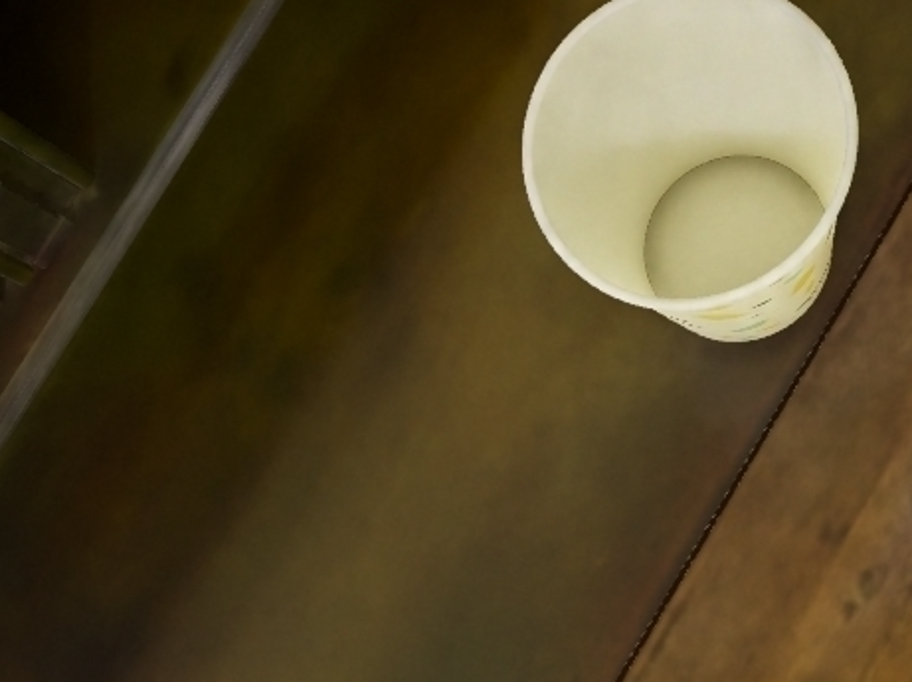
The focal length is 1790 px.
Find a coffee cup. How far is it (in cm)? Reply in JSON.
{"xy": [628, 139], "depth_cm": 53.0}
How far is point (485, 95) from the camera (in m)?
0.595
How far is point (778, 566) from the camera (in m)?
0.558
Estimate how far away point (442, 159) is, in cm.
59.3
